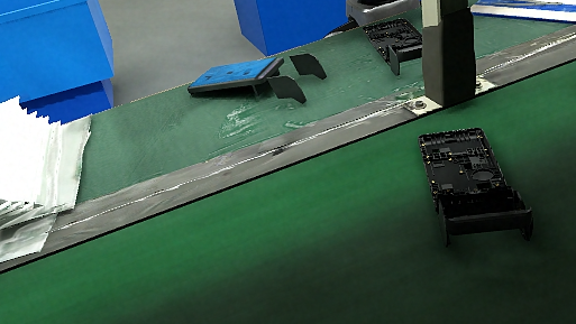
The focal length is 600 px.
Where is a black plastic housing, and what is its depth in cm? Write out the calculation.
Position in the image: (454, 175)
Opposite edges: (432, 198), (505, 180)
Size in the image = √((505 - 432)² + (198 - 180)²) = 75 px
True size ≈ 7.9 cm
Depth = focal length × true size / size in the image = 600 × 7.9 / 75 = 63.2 cm
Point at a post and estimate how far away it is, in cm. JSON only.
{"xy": [445, 67], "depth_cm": 75.1}
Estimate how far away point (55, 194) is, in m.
0.764
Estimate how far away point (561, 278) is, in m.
0.521
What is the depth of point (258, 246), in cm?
63.3
